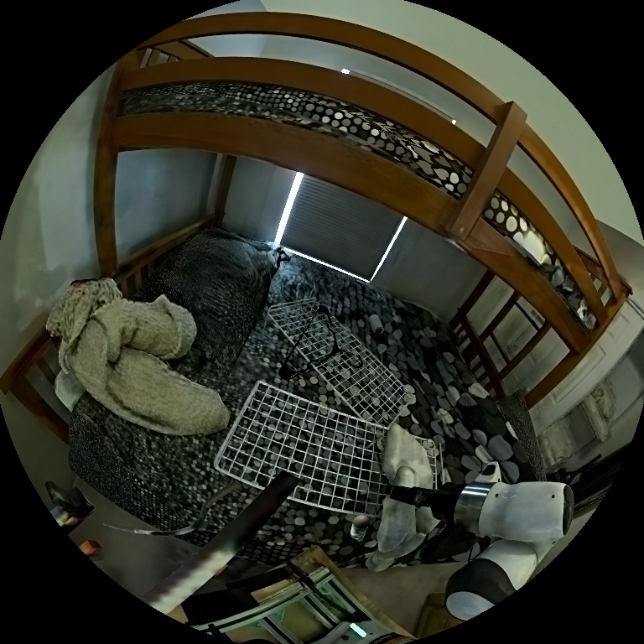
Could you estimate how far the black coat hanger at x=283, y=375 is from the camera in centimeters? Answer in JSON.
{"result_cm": 59.9}

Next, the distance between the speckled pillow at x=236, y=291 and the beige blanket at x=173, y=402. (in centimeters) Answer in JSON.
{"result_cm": 47.1}

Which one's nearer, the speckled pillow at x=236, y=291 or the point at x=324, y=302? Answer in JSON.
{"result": "speckled pillow at x=236, y=291"}

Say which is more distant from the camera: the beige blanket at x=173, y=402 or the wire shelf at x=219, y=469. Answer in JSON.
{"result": "beige blanket"}

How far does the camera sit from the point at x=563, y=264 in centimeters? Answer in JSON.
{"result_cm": 41.4}

